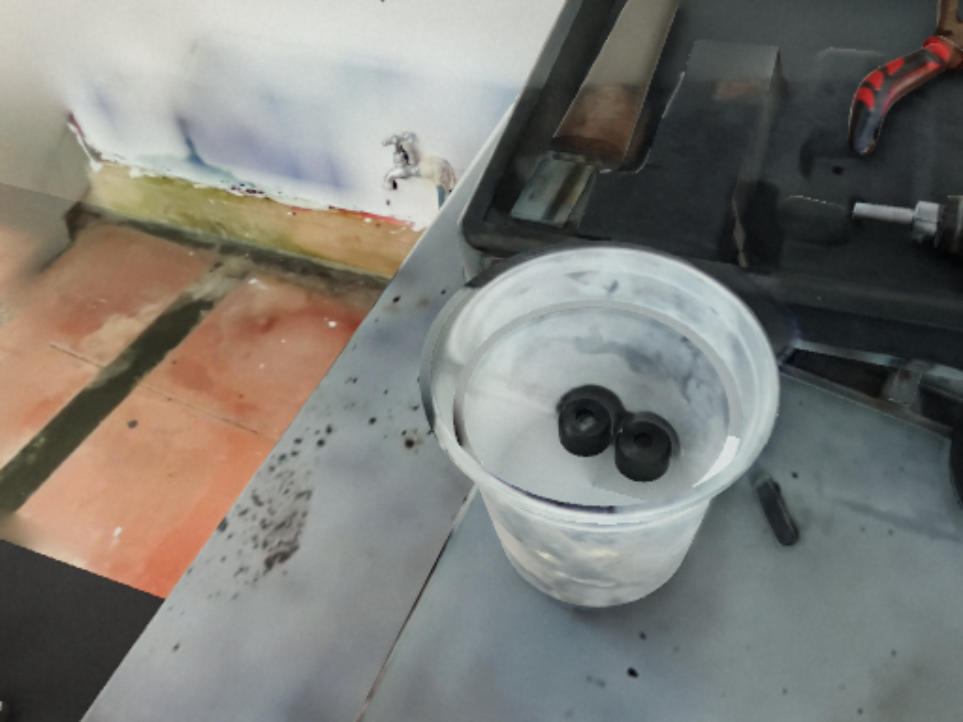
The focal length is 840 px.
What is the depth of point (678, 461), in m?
0.35
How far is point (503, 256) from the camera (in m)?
0.36
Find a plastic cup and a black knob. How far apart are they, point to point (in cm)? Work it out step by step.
Plastic cup: pixel (661, 363), depth ≈ 33.2 cm
Black knob: pixel (642, 463), depth ≈ 33.4 cm
Offset in the image plane ≈ 4.0 cm
Depth offset = 33.4 − 33.2 = 0.2 cm
Total distance = √(offset in the image plane² + depth offset²) = √(4.0² + 0.2²) = 4.0 cm
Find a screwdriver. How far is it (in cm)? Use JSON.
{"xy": [950, 230], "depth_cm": 34.8}
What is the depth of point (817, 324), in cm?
32.4
